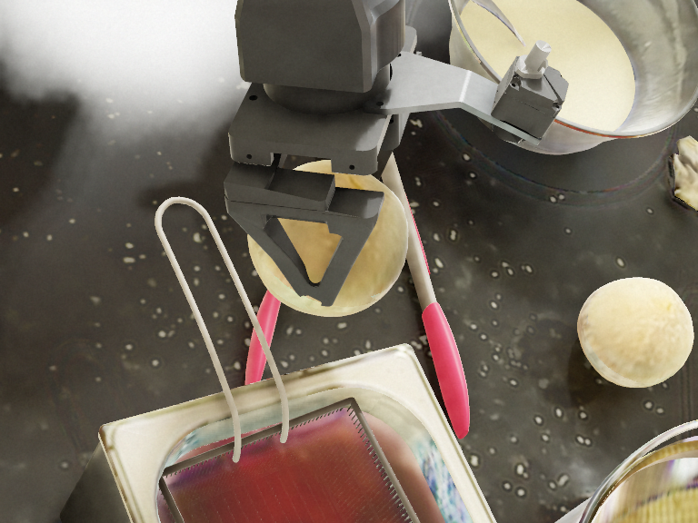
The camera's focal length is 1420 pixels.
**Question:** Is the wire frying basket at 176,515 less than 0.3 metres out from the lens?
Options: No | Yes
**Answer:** No

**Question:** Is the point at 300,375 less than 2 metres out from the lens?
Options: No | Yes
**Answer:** Yes

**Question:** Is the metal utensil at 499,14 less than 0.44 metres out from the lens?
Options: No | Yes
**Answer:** No

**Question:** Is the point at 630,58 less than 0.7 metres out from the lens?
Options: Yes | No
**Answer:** No

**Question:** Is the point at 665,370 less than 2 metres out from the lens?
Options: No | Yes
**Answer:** Yes

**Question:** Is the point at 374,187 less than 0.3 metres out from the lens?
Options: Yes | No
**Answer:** No

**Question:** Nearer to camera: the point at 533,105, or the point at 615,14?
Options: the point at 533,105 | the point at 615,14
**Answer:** the point at 533,105

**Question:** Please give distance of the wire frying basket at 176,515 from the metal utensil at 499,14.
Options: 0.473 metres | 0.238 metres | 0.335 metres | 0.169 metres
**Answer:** 0.473 metres

